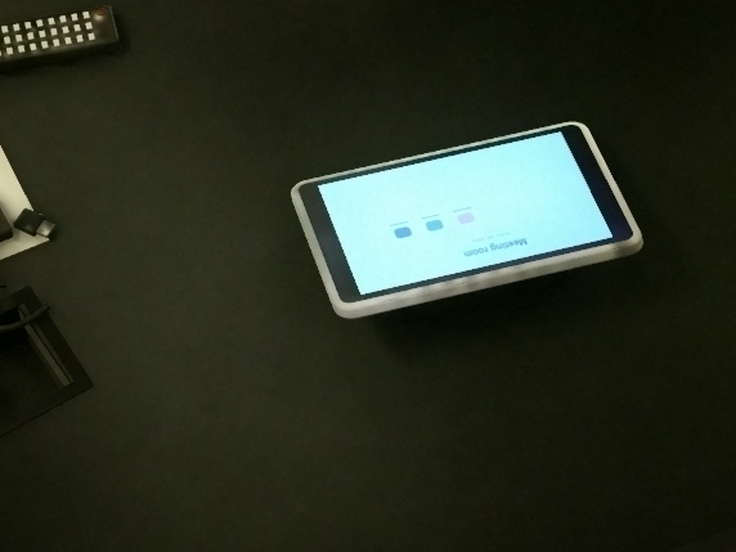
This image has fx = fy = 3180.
depth of the small dongle at [26, 218]
Reply in plain English.
Answer:
Looks like 9.0 feet.
Checking: how far is the black remote control at [50, 45] from my camera right now? Reply in plain English.
Answer:
9.2 feet, roughly.
In the actual world, the black remote control at [50, 45] is how far from the small dongle at [26, 218]? Reply in plain English.
Answer:
It's about 0.6 feet.
